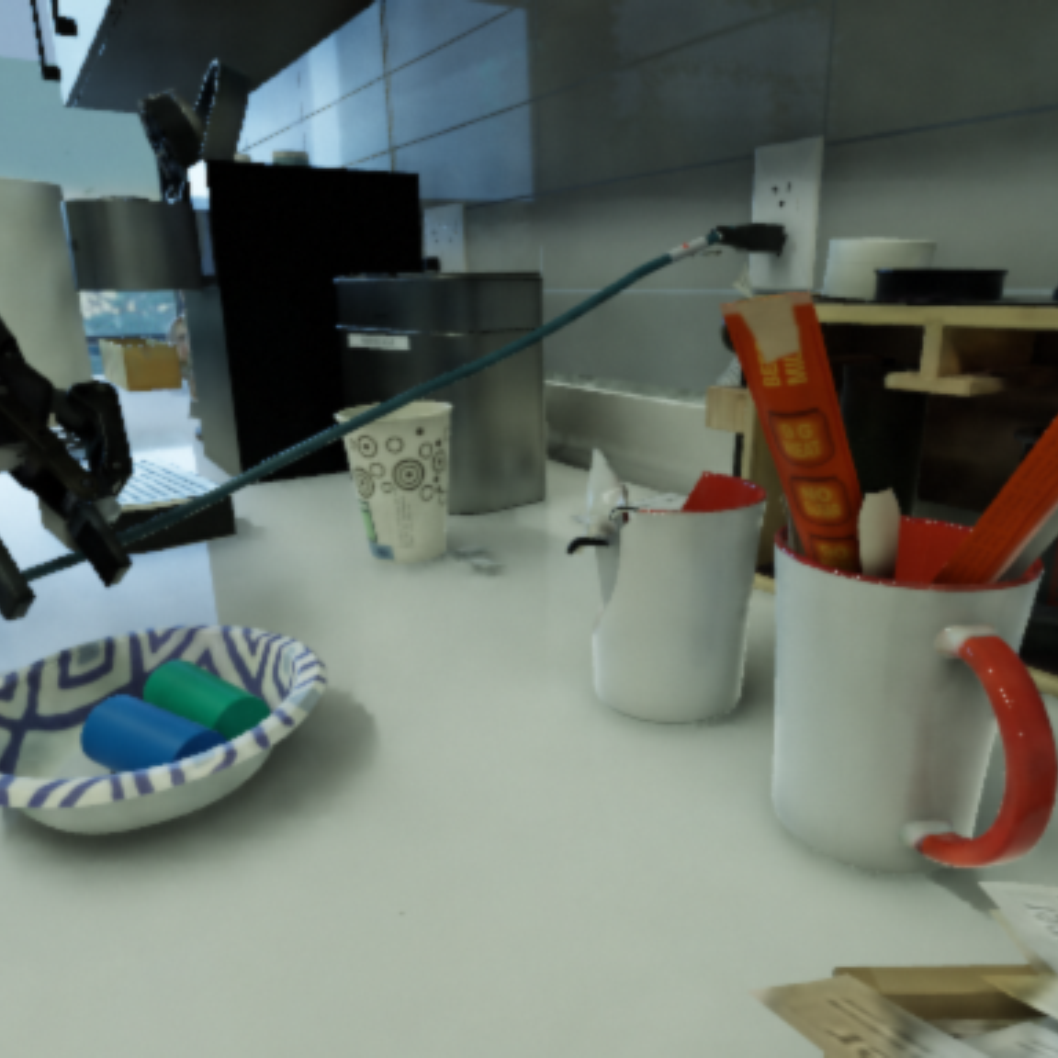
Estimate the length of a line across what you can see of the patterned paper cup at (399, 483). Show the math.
Physical span ≈ 6.8 cm
Opposite edges: (355, 483), (446, 483)
Apparent span = 446 − 355 = 91 px
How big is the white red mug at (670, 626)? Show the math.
Physical span ≈ 12.4 cm
Opposite edges: (657, 724), (689, 493)
Apparent span = √((689 − 657)² + (724 − 493)²) = 233 px
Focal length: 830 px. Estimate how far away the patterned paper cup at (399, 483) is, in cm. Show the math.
Distance from the camera = focal length × physical span ÷ apparent span = 830 × 6.8 ÷ 91 = 62.0 cm
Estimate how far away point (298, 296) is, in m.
0.881
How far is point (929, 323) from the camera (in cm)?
44.5
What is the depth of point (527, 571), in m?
0.619
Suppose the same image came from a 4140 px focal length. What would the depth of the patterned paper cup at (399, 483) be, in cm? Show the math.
Distance from the camera = focal length × physical span ÷ apparent span = 4140 × 6.8 ÷ 91 = 309.4 cm
